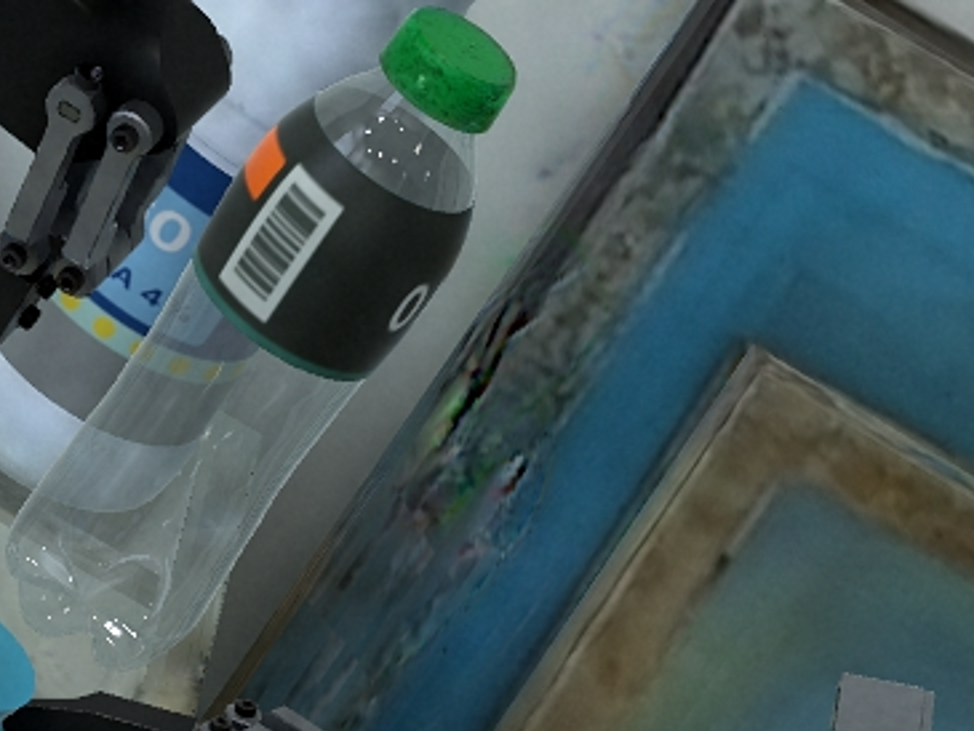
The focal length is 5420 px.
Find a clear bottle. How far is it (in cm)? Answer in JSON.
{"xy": [348, 206], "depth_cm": 142.5}
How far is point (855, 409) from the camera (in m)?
1.748
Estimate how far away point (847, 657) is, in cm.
176.0
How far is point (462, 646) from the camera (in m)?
1.809
